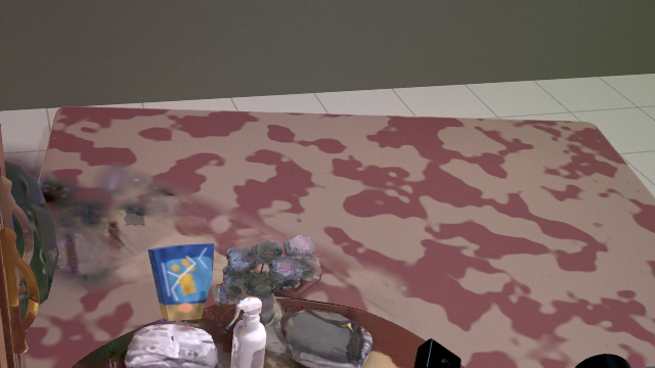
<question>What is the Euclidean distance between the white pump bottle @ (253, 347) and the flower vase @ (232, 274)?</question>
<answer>About 0.14m, straight-line.</answer>
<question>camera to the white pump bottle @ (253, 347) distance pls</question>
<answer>It's roughly 1.25m from the lens.</answer>
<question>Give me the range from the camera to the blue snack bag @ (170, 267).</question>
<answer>It's 1.39m away.</answer>
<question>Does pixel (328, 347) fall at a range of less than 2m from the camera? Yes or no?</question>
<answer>yes</answer>
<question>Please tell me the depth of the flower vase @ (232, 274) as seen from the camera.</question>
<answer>Depth: 1.35m.</answer>
